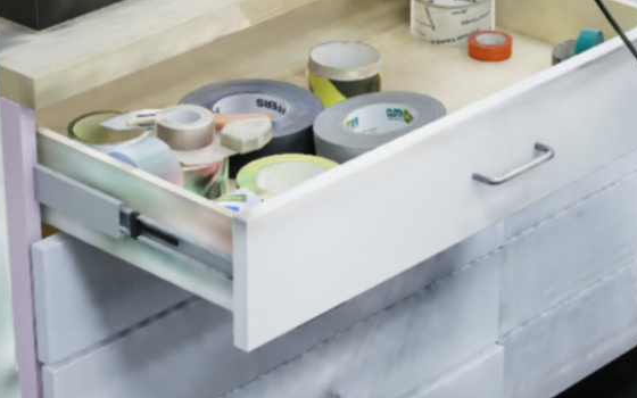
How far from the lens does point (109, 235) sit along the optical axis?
231.6cm

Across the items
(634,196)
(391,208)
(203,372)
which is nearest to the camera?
(391,208)

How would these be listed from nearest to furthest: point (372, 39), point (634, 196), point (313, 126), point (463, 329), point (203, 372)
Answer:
point (313, 126)
point (203, 372)
point (372, 39)
point (463, 329)
point (634, 196)

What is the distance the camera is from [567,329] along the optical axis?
10.422 feet

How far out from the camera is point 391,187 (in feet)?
7.433

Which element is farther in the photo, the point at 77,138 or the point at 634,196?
the point at 634,196

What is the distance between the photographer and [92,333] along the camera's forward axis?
2.459m

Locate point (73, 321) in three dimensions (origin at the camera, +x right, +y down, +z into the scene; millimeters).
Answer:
(-258, 129, 2430)

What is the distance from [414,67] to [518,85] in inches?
12.62

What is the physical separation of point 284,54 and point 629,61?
0.436 m

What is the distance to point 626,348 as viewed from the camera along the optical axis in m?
3.314

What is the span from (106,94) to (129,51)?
0.861 ft

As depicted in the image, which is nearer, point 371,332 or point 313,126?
point 313,126

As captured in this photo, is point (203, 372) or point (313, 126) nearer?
point (313, 126)

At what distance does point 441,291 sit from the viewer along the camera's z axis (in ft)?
9.569

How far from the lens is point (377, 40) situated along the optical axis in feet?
9.095

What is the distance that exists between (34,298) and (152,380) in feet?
0.665

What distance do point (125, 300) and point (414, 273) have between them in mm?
497

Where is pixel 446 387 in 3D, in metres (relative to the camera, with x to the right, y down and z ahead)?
(0.164, 0.242, 2.970)

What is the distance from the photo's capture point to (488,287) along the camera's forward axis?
2.993 metres

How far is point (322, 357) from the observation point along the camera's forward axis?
109.11 inches

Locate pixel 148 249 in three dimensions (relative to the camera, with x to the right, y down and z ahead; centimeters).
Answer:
(-16.8, 5.0, 227.9)

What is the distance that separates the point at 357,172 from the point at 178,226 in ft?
0.597
